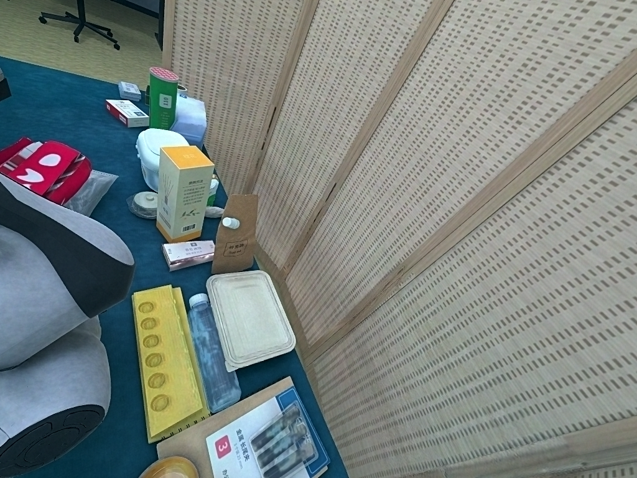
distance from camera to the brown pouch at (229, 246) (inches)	20.7
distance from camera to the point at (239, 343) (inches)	17.2
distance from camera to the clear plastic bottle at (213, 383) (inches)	15.4
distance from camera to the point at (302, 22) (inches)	39.9
